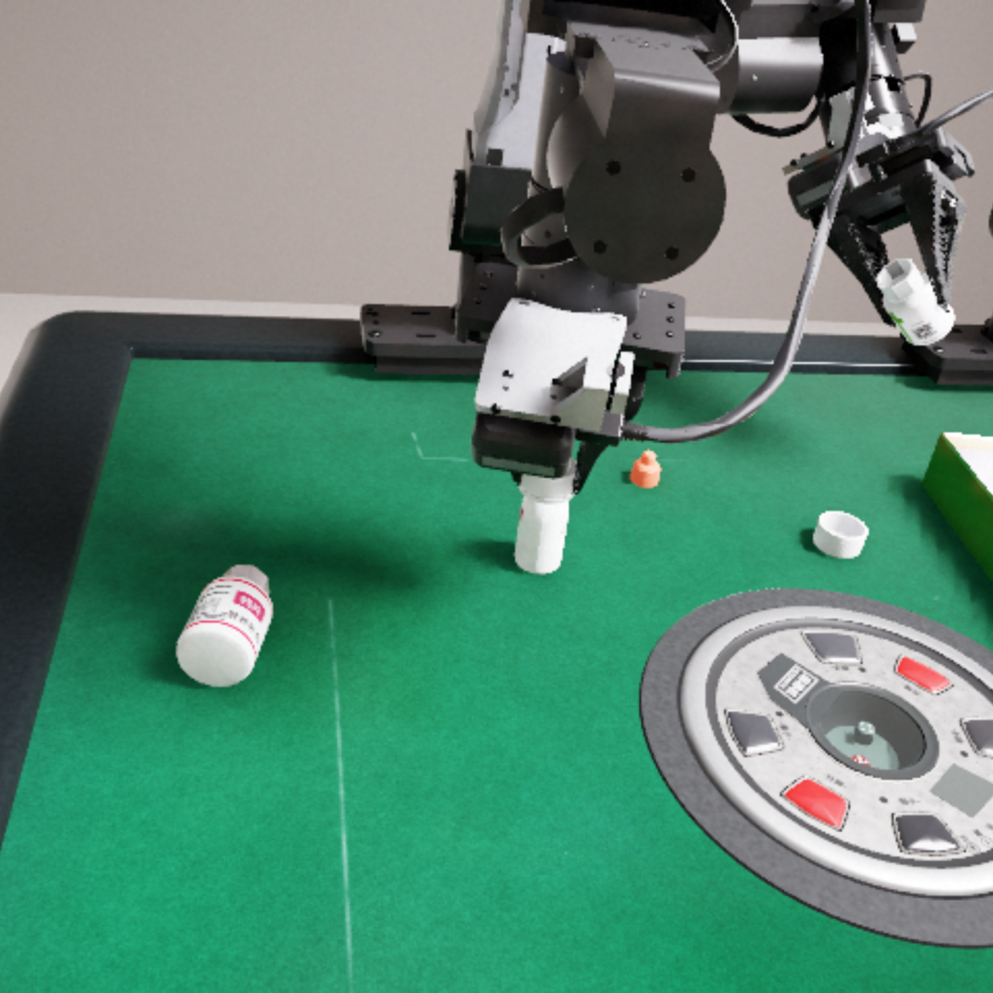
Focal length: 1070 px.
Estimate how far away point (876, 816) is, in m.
0.488
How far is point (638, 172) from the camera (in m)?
0.361
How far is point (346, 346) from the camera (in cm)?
80.3
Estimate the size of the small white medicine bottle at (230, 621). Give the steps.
Actual size ~ 6.5 cm
Edge pixels: (202, 682), (256, 567)
Apparent size = sqrt((256 - 202)**2 + (682 - 567)**2) = 127 px
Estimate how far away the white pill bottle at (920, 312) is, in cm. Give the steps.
Actual size ~ 6.0 cm
Edge pixels: (886, 264), (940, 339)
Apparent size = sqrt((940 - 886)**2 + (339 - 264)**2) = 92 px
Distance from the camera = focal length * actual size / apparent size = 1070 * 6.0 / 92 = 69.8 cm
